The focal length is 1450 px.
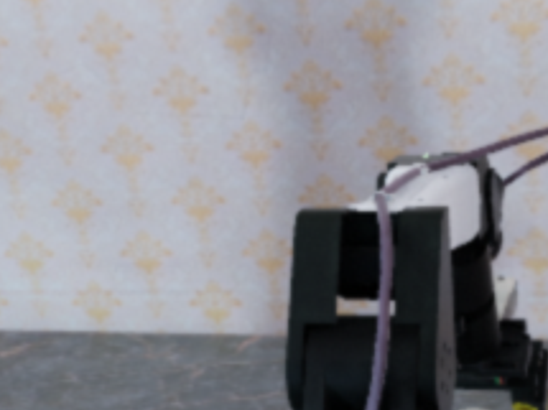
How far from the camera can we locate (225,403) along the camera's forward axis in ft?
4.831

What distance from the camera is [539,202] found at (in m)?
1.453

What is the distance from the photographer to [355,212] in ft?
2.880

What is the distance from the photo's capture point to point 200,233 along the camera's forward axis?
157.3cm

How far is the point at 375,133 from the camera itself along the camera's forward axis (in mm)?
1469

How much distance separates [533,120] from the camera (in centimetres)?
141.9
